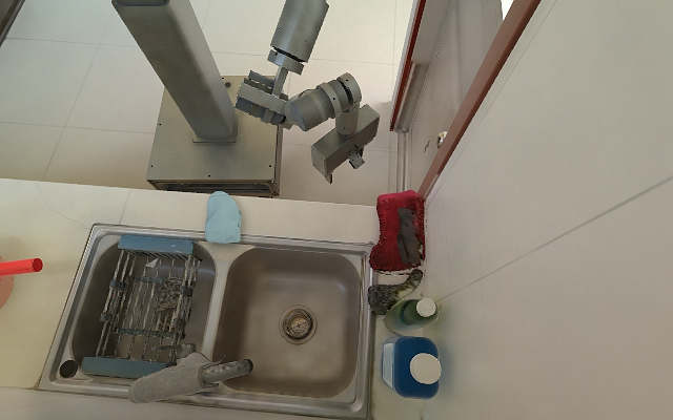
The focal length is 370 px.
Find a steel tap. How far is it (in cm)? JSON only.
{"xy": [232, 372], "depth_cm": 58.6}
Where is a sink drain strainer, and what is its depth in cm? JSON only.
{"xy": [303, 322], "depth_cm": 111.5}
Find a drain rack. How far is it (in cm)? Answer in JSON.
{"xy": [124, 368], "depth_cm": 85.7}
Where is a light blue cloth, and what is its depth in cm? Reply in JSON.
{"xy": [223, 222], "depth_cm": 95.9}
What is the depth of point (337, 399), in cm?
83.9
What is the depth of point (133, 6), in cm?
95.8
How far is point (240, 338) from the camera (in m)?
1.036
